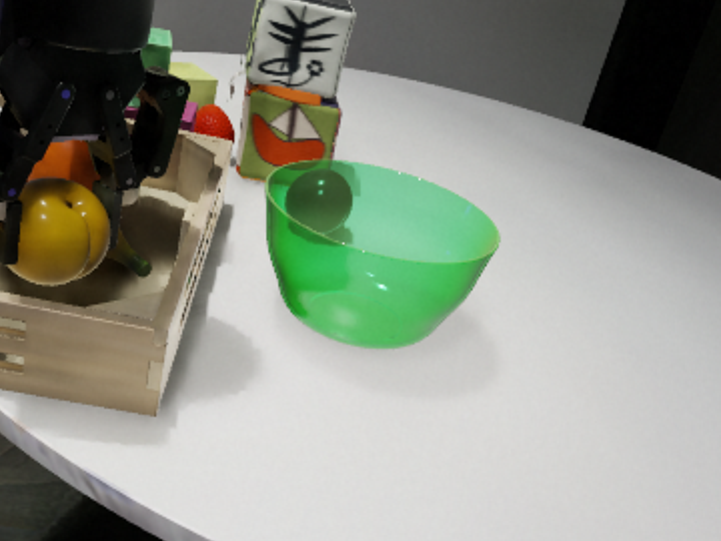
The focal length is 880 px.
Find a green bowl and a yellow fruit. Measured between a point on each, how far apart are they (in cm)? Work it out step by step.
Green bowl: at (373, 243), depth ~ 63.3 cm
Yellow fruit: at (57, 243), depth ~ 47.1 cm
Offset across the image ~ 17.5 cm
Depth offset = 63.3 - 47.1 = 16.2 cm
Straight-line distance = sqrt(offset across the image**2 + depth offset**2) = sqrt(17.5**2 + 16.2**2) = 23.8 cm
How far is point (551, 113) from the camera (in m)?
1.834
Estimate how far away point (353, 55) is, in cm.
174.5
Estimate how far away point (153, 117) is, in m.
0.517
